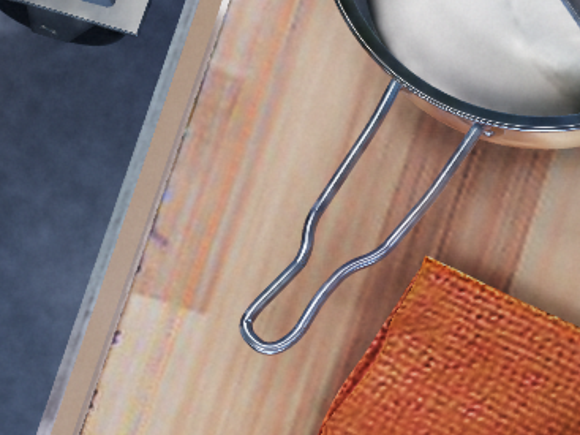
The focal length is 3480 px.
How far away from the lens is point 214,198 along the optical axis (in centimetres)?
77.5

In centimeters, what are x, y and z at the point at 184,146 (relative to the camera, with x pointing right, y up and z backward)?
(-2.4, 1.6, -77.9)

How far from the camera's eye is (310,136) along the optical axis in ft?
2.550

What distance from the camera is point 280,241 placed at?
770 millimetres

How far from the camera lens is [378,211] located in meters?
0.771

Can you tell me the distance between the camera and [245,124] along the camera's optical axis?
779 mm

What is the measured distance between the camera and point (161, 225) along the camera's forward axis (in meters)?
0.774

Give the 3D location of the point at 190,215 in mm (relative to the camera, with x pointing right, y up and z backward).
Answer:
(-22, 0, -774)

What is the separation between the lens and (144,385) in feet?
2.502

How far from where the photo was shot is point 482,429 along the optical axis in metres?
0.746

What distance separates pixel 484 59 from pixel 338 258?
0.184ft

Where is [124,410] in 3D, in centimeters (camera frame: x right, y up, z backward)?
(-3.6, -4.2, -76.1)

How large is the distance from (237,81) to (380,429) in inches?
3.52

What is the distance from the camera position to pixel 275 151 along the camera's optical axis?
0.777 meters
